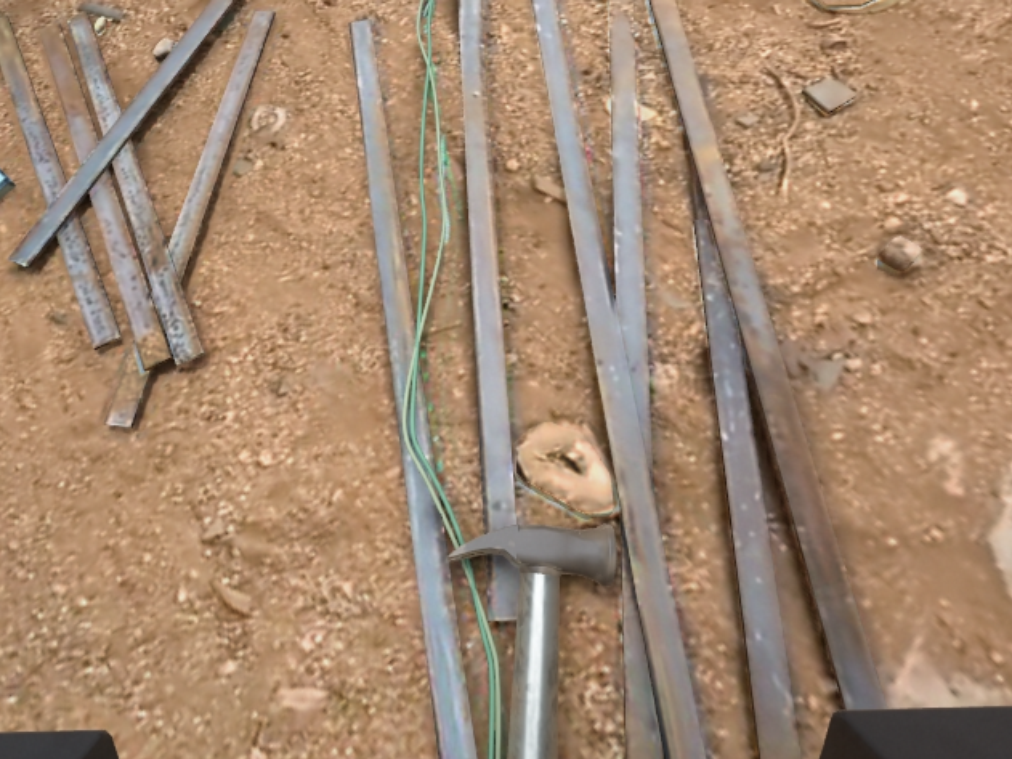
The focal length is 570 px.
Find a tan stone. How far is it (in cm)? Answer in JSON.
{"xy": [550, 469], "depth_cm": 32.2}
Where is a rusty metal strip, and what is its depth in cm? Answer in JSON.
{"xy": [170, 316], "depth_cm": 37.5}
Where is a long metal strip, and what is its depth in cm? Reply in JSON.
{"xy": [684, 729], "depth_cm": 26.9}
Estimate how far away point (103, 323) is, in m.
0.38
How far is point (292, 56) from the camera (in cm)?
46.5
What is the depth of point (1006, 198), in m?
0.38
